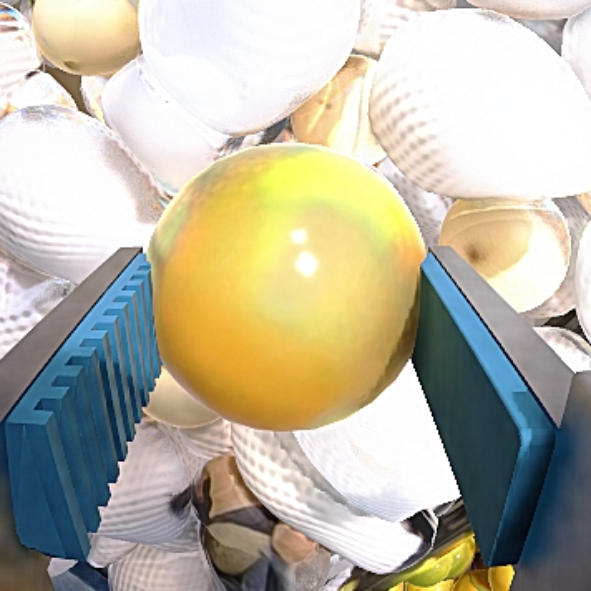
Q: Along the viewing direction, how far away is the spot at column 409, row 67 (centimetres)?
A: 24.1
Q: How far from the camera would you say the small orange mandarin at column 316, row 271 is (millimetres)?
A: 69
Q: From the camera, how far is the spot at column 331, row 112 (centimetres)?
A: 29.6
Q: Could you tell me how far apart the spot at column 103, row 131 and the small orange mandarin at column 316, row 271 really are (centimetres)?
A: 23.7
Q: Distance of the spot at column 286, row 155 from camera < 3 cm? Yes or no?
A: No
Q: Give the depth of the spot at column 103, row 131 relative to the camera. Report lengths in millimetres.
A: 269
